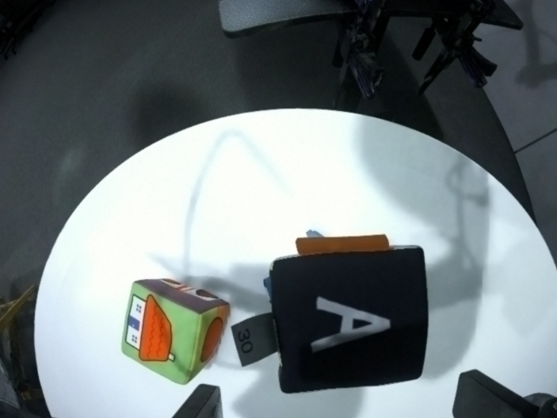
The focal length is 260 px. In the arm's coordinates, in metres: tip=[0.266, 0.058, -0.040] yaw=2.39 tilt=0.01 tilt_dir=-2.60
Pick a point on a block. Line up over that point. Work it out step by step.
Block: pixel (372, 302)
Going straight down, the gripper lands at: (333, 363)
Error right in the picture ≈ 0.017 m
Error up in the picture ≈ 0.031 m
Picture right, in the arm's axes = (cos(yaw), sin(yaw)) = (cos(2.39), sin(2.39)) = (-0.731, 0.683)
Picture up, in the arm's axes = (-sin(yaw), cos(yaw)) = (-0.683, -0.731)
Move = error right × picture right + error up × picture up = 0.017 × (-0.731, 0.683) + 0.031 × (-0.683, -0.731) = (-0.034, -0.011) m
Goal = tip + move = (0.266, 0.058) + (-0.034, -0.011) = (0.232, 0.047) m
Length of the move = √((-0.034)² + (-0.011)²) = 0.036 m
Lined up to begin with (within 0.02 m)? 0.036 ≥ 0.02, so no
